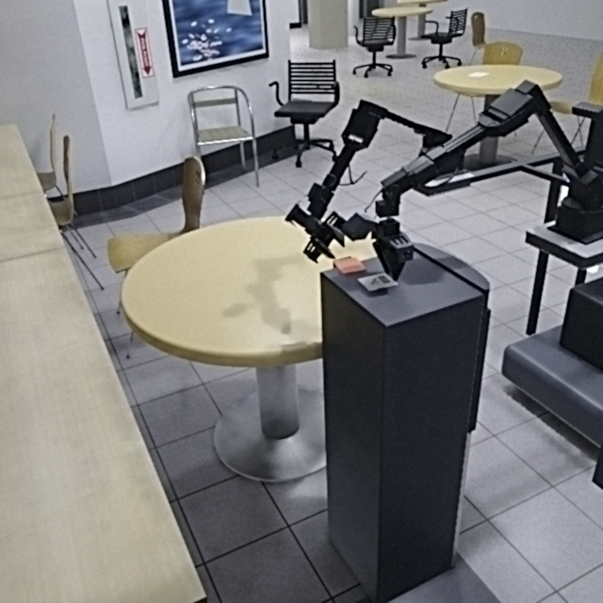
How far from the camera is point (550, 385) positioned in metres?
2.351

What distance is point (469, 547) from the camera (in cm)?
195.4

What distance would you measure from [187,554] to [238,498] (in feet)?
3.548

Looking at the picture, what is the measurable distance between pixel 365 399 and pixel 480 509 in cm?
89.5

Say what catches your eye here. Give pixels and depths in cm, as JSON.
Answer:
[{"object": "white sachet", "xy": [373, 281], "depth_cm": 145.8}, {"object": "tall dark box", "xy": [399, 436], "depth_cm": 148.1}]

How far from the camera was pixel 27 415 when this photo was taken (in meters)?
1.483

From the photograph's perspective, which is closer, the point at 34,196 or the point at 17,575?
the point at 17,575

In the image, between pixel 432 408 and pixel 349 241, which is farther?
pixel 349 241

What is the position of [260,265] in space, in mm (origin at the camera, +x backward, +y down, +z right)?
(-2138, -128, -144)

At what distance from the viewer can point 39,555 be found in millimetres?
1130

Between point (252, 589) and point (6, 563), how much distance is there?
3.057ft

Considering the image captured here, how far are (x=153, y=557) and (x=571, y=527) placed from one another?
4.888 ft

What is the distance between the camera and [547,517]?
2041 mm

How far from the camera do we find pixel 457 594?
71.50 inches

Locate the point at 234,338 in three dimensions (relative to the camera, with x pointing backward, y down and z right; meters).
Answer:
(-1.739, 0.107, -0.193)

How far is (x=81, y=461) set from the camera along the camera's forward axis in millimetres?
1338

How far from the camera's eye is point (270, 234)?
93.26 inches

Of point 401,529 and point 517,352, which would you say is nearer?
point 401,529
